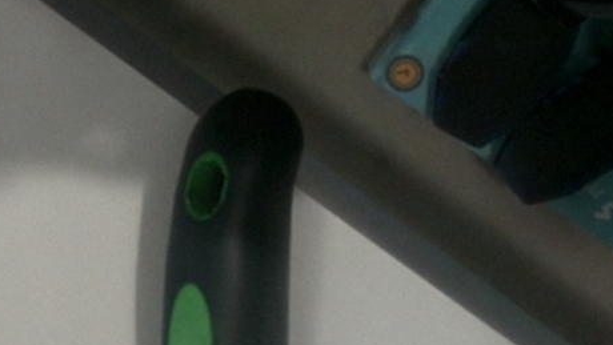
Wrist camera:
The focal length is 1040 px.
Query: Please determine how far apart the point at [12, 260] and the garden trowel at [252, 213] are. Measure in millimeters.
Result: 79 millimeters
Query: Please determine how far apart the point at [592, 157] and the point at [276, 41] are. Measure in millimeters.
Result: 316 millimeters
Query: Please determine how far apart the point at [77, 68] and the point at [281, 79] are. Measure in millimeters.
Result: 789 millimeters
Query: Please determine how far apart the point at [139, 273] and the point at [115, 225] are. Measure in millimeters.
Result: 14 millimeters
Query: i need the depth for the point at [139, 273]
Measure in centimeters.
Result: 26.9 centimeters
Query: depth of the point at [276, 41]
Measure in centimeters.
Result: 102.2 centimeters
